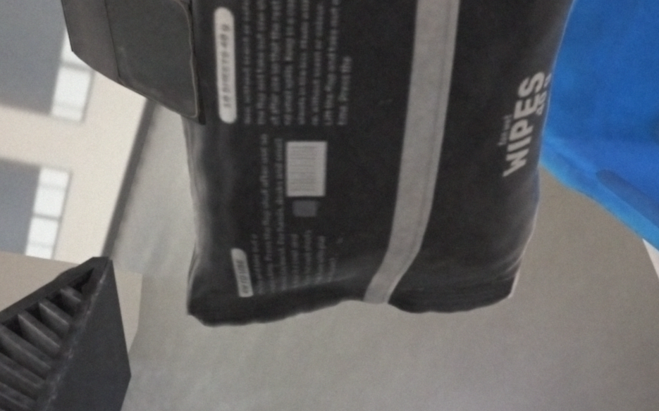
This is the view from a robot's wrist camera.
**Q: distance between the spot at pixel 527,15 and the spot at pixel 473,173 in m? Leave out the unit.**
0.034

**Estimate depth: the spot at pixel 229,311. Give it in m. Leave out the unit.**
0.205

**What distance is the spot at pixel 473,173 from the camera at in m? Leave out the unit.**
0.161

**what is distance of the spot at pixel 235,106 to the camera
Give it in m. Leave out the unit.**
0.146

